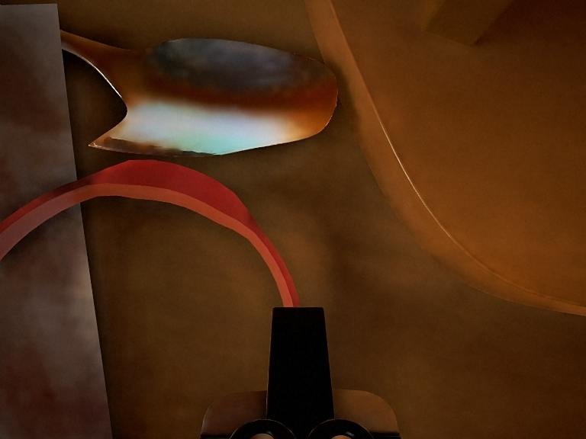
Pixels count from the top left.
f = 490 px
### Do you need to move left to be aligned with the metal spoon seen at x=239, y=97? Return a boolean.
True

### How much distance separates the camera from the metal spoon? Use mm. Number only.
162

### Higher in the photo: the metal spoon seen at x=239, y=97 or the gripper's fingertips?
The metal spoon seen at x=239, y=97

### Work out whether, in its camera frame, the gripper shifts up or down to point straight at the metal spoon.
up

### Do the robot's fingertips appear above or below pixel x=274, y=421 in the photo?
Above

